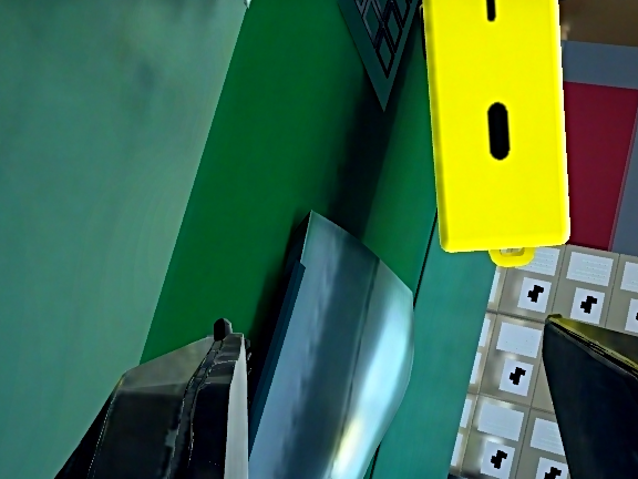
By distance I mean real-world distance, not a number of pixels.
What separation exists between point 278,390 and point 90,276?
6.98 inches

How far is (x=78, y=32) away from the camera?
262 millimetres

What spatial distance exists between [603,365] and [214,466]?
40 mm

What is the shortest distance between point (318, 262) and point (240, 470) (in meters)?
0.382

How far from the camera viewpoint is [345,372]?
1.752 ft

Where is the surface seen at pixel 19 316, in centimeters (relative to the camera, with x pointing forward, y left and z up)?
(26.1, 9.7, -2.5)

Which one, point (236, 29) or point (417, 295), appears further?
point (417, 295)

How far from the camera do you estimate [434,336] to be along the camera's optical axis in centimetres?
82.8

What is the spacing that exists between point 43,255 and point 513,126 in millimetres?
190

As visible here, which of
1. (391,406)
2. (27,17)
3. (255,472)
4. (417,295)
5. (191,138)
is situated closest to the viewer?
(27,17)

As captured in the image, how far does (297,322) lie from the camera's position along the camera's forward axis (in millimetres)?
450

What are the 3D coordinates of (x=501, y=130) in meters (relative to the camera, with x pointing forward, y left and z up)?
(0.121, -0.028, 0.017)

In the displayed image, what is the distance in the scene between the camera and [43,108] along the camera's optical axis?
254 mm

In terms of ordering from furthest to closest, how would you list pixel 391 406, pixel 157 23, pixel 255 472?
pixel 391 406 > pixel 255 472 > pixel 157 23

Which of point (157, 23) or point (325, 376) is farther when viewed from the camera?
point (325, 376)

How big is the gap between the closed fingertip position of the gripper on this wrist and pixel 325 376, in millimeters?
402

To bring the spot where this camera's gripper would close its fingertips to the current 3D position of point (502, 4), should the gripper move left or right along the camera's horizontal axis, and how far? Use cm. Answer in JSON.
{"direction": "right", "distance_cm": 1.8}

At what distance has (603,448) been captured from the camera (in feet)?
0.265

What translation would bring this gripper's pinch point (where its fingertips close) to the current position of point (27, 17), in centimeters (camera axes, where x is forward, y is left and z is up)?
(13.6, 9.6, 7.9)

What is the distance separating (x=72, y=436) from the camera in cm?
29.9

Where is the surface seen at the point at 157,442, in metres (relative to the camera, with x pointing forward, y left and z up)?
(0.067, 0.013, -0.017)

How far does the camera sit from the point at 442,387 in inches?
35.99

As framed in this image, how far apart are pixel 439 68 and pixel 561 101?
0.019 meters

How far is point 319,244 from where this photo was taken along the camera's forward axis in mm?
462

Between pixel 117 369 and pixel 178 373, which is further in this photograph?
pixel 117 369

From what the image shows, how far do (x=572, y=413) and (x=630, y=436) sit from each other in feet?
0.061

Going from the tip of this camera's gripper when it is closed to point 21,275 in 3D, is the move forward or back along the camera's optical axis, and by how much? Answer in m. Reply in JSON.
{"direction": "forward", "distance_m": 0.154}
